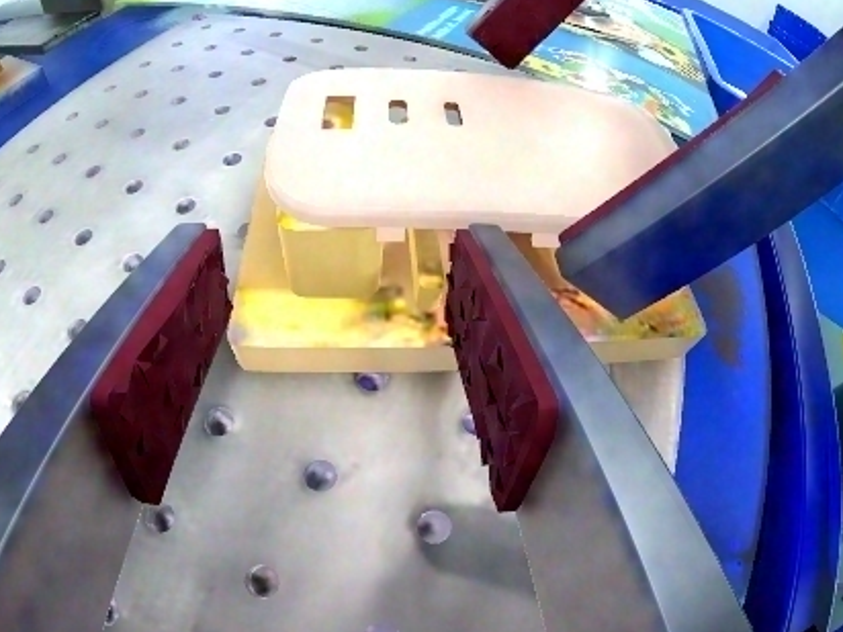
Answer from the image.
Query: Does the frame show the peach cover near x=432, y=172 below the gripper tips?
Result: No.
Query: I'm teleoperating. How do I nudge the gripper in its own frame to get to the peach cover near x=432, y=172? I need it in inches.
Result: Go 0.6 in right, 0.6 in up and 0.4 in forward.
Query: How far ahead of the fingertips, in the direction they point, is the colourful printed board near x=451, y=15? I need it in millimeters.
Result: 202 mm or so.
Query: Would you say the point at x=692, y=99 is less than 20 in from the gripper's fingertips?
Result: yes
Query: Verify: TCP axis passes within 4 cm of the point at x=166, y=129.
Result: no
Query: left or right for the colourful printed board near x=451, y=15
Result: I'd say right.
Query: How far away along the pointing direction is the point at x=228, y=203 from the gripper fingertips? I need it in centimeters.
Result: 5.8 cm from the fingertips.
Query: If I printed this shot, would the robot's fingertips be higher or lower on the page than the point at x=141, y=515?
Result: In the shot, the robot's fingertips appear higher than the point at x=141, y=515.
